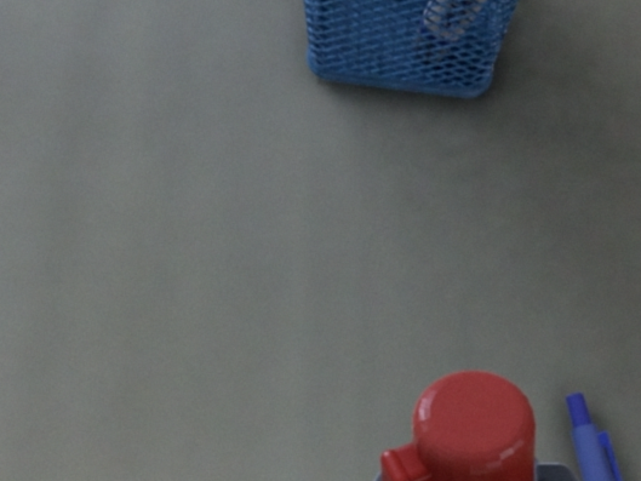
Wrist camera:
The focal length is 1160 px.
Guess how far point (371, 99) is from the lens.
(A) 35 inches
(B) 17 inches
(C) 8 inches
B
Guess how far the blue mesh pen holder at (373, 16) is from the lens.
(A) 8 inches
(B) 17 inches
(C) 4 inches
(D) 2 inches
B
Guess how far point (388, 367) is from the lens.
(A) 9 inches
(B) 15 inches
B
